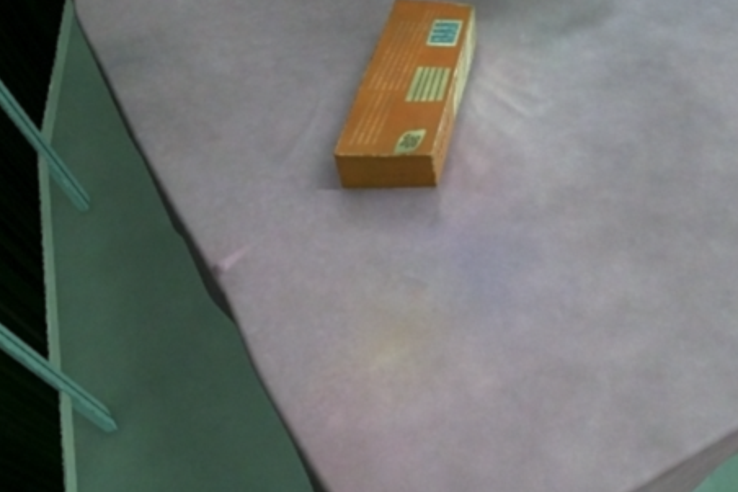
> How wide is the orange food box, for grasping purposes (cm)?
approximately 9.7 cm
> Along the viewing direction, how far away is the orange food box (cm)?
approximately 61.7 cm
